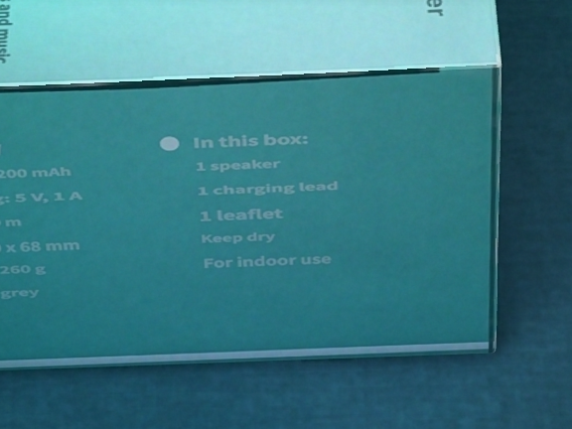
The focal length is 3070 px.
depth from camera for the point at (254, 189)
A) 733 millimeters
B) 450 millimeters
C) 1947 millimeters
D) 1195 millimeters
A)
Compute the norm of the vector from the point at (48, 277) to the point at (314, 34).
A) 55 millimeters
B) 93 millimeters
B)
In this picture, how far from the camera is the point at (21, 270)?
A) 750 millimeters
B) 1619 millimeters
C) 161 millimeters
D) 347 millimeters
A)
